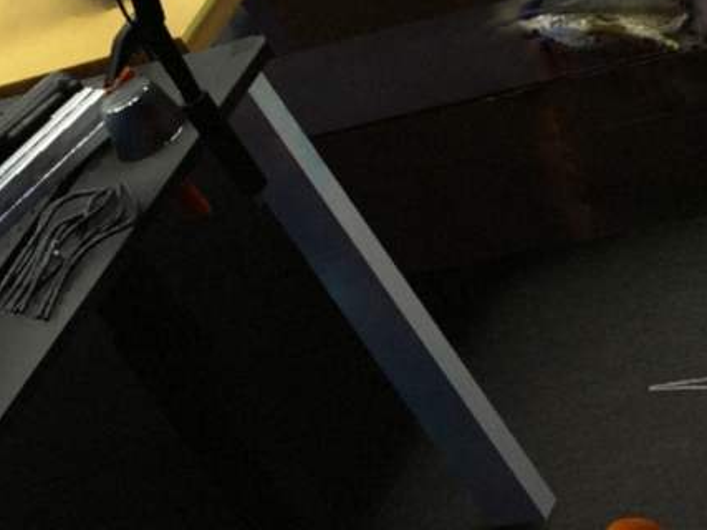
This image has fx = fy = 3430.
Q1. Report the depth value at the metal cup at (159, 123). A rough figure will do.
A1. Approximately 3.3 meters.

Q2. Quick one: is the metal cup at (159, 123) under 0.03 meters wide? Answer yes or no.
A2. No.

